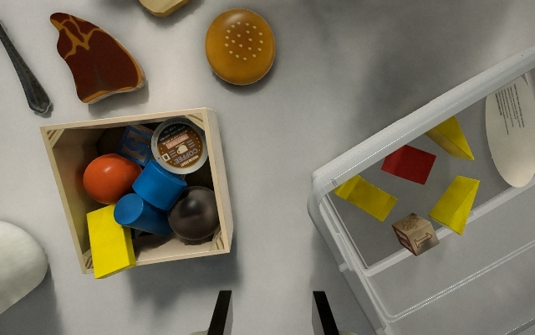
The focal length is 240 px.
Next target the cake server at (29, 84): what gripper-frame move gets the fingertips there (centimetres)?
=> left by 23.6; up by 14.3; forward by 12.0
As viewed from the wrist camera, by how much is the brown toy steak at (115, 74) above or below the gripper's line (centimetres)?
=> up by 15.2
Measure the sideways offset of the flat yellow block at (118, 245) from the jaws. Report lengths in centimetres.
=> left by 13.2
Seen from my wrist camera, is the yellow wedge at (456, 213) above or below my line, and how far (centimetres)?
=> up by 0.8
For a straight-on approach to the blue block at (160, 184), what lateral and vertical repositioning does the gripper need first (centimetres)?
=> left by 9.7; up by 5.2
